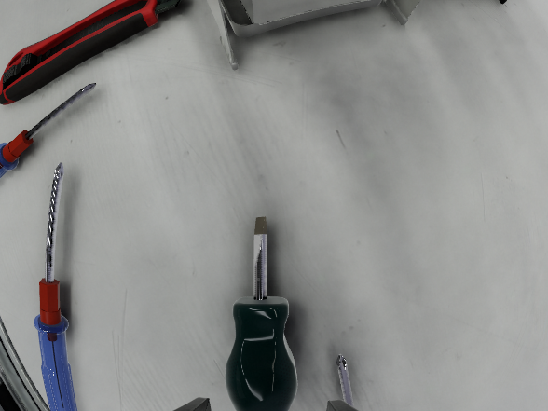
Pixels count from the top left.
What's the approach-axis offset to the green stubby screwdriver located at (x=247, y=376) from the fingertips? 1.5 centimeters
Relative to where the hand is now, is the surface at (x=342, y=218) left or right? Right
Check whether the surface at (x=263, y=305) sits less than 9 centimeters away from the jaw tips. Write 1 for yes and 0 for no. 1
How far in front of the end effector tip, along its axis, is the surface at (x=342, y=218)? 6.6 centimeters
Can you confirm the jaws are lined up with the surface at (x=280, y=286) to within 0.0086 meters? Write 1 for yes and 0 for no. 0
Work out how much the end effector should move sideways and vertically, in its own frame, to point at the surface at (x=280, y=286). Right: 0.6 centimeters / up: 2.0 centimeters
